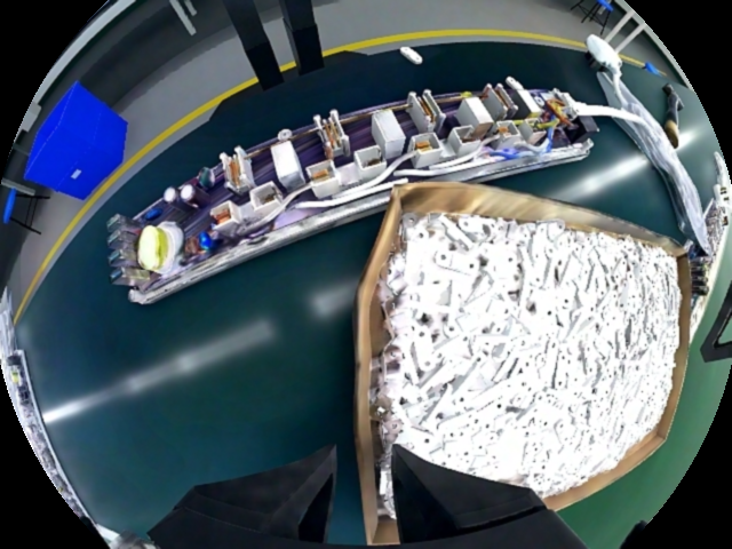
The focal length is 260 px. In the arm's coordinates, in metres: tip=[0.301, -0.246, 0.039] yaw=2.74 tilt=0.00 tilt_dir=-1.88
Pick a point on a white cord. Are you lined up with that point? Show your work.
White cord: pixel (587, 111)
Going straight down, the gripper lands at: (364, 447)
Gap right in the image ≈ 0.172 m
Gap up in the image ≈ 0.208 m
Image right, in the arm's axes = (cos(yaw), sin(yaw)) = (cos(2.74), sin(2.74)) = (-0.920, 0.391)
Image up, in the arm's axes = (-sin(yaw), cos(yaw)) = (-0.391, -0.920)
Move = gap right * image right + gap up * image up = 0.172 * (-0.920, 0.391) + 0.208 * (-0.391, -0.920) = (-0.240, -0.124) m
New position = tip + move = (0.301, -0.246) + (-0.240, -0.124) = (0.061, -0.370) m
Length of the move = sqrt((-0.240)^2 + (-0.124)^2) = 0.270 m
Lined up (within 0.02 m)? 0.270 >= 0.02, so no
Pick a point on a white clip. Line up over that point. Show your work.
White clip: pixel (454, 261)
Going straight down, the gripper lands at: (364, 447)
Gap right in the image ≈ 0.039 m
Gap up in the image ≈ 0.086 m
Image right, in the arm's axes = (cos(yaw), sin(yaw)) = (cos(2.74), sin(2.74)) = (-0.920, 0.391)
Image up, in the arm's axes = (-sin(yaw), cos(yaw)) = (-0.391, -0.920)
Move = gap right * image right + gap up * image up = 0.039 * (-0.920, 0.391) + 0.086 * (-0.391, -0.920) = (-0.070, -0.064) m
New position = tip + move = (0.301, -0.246) + (-0.070, -0.064) = (0.231, -0.310) m
Length of the move = sqrt((-0.070)^2 + (-0.064)^2) = 0.095 m
Lined up before moving (within 0.02 m)? 0.095 >= 0.02, so no
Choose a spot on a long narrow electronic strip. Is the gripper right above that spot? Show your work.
Long narrow electronic strip: pixel (364, 158)
Going straight down, the gripper lands at: (364, 447)
Gap right in the image ≈ 0.000 m
Gap up in the image ≈ 0.137 m
Image right, in the arm's axes = (cos(yaw), sin(yaw)) = (cos(2.74), sin(2.74)) = (-0.920, 0.391)
Image up, in the arm's axes = (-sin(yaw), cos(yaw)) = (-0.391, -0.920)
Move = gap right * image right + gap up * image up = 0.000 * (-0.920, 0.391) + 0.137 * (-0.391, -0.920) = (-0.054, -0.126) m
New position = tip + move = (0.301, -0.246) + (-0.054, -0.126) = (0.247, -0.372) m
Length of the move = sqrt((-0.054)^2 + (-0.126)^2) = 0.137 m
Lined up (within 0.02 m)? 0.137 >= 0.02, so no
